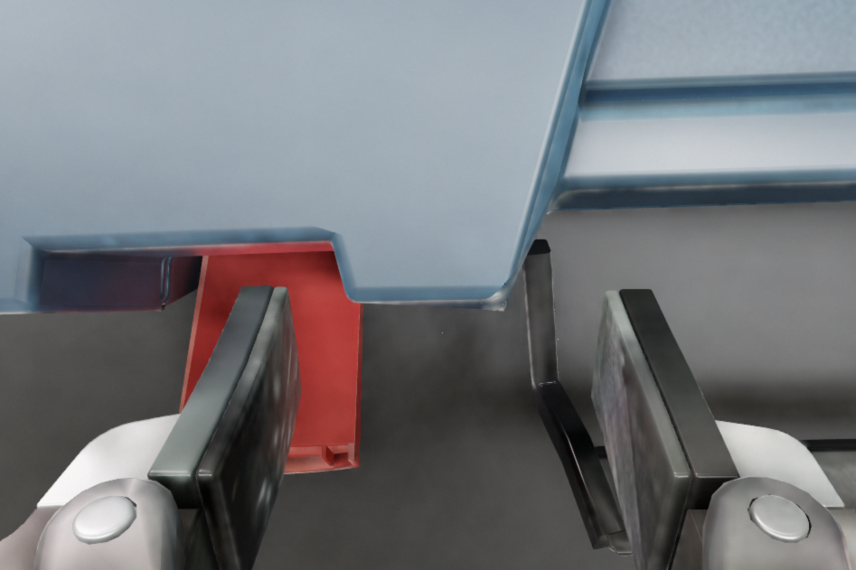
Query: how do i move the hand so it points straight at the surface at (151, 349), left/right and up/down
Options: left: 8.2 centimeters; up: 5.1 centimeters | left: 8.2 centimeters; down: 5.1 centimeters | right: 8.2 centimeters; up: 5.1 centimeters | right: 8.2 centimeters; down: 5.1 centimeters
Result: left: 8.2 centimeters; down: 5.1 centimeters
Query: How far is it, along the gripper's heading, from the fingertips to the surface at (151, 349)?
Options: 8.8 centimeters | 6.2 centimeters | 12.6 centimeters | 4.3 centimeters
Result: 6.2 centimeters
